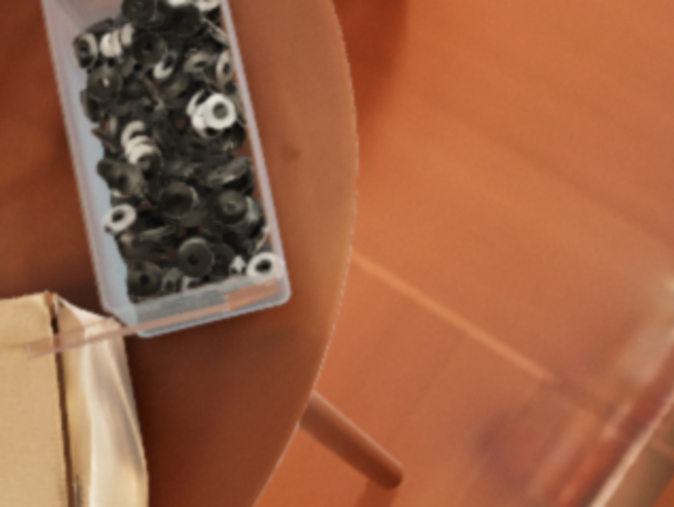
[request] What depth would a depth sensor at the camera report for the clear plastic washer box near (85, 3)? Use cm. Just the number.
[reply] 115.0
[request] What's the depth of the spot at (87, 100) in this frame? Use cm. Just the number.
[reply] 113.5
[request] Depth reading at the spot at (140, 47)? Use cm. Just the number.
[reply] 113.4
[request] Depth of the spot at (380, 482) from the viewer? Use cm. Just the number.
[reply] 186.9
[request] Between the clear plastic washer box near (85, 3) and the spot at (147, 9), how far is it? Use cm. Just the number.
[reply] 3.1
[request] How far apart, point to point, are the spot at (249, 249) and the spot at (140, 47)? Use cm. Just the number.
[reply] 10.5
